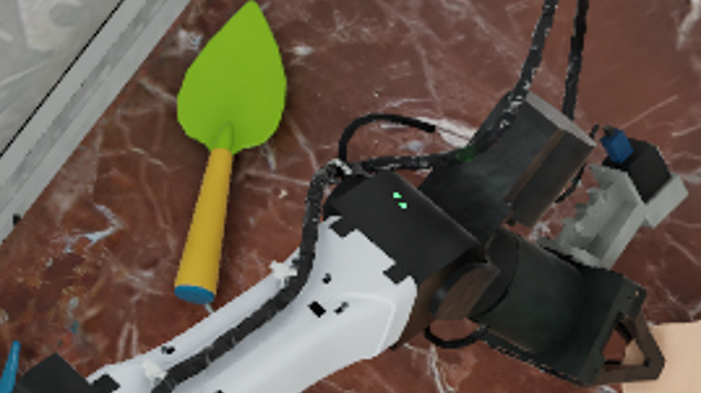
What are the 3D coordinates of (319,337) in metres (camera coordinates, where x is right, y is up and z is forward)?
(-0.015, -0.070, 1.104)

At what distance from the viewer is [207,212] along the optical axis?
1477mm

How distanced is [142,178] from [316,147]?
12.0 centimetres

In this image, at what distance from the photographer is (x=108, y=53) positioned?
1.593 metres

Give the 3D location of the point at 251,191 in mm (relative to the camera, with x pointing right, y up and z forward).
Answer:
(-66, 3, 1502)

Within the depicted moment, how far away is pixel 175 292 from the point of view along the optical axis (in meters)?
1.464

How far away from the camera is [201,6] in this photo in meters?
1.555

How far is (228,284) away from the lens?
1.482 m

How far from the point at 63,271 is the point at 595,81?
1.238 feet

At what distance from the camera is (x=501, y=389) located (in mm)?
1431

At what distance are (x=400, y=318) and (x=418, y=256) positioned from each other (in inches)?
1.32

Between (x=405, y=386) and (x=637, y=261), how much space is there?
17.2 centimetres

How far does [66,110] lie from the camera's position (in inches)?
62.37

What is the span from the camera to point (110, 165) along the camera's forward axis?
152.4 cm
